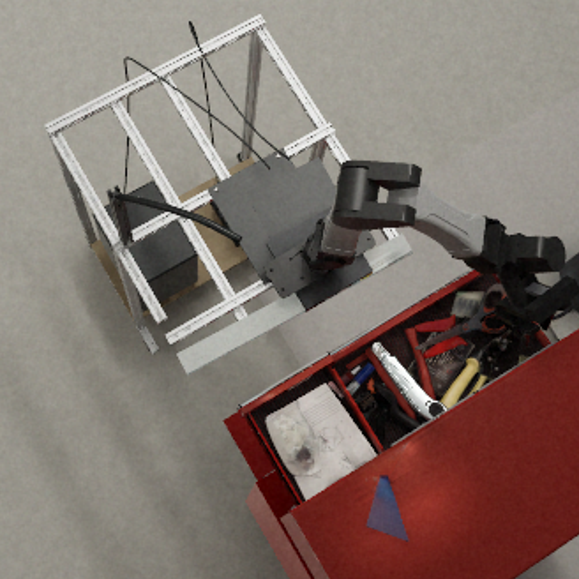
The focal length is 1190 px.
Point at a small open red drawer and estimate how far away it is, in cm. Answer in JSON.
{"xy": [276, 394], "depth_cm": 196.2}
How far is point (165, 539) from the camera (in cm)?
280.3
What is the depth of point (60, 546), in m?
2.780
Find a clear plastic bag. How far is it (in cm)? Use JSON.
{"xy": [306, 456], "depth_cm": 195.5}
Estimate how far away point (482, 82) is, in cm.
324.7
